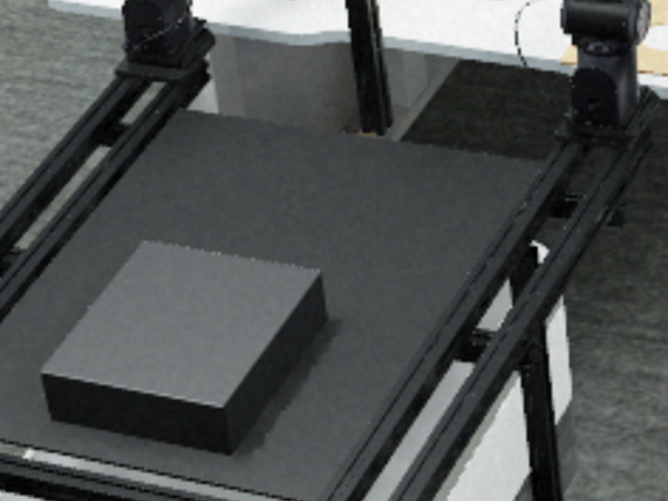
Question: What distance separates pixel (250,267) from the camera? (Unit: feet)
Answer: Somewhere near 12.2 feet.

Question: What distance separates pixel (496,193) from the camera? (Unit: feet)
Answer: Somewhere near 12.8 feet.

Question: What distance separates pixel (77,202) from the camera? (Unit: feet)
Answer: Somewhere near 13.1 feet.

